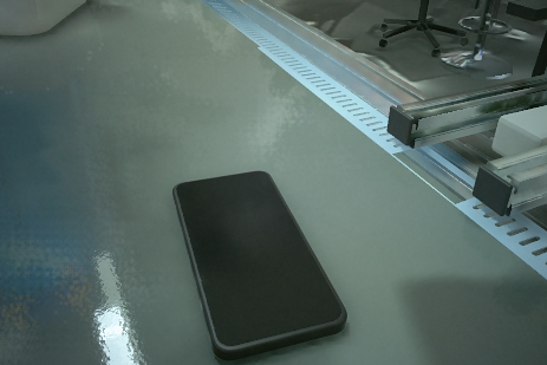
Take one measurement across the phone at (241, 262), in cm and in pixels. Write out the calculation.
Real size ≈ 7.5 cm
Endpoints: (192, 275), (309, 245)
Size in the image = √((309 − 192)² + (275 − 245)²) = 121 px
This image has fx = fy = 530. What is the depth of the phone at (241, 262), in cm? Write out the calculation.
Depth = focal length × real size / size in the image = 530 × 7.5 / 121 = 32.9 cm
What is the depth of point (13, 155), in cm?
43.8
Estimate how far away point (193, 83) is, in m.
0.575
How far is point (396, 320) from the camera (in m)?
0.297
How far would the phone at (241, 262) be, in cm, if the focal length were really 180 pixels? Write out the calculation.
Depth = focal length × real size / size in the image = 180 × 7.5 / 121 = 11.2 cm
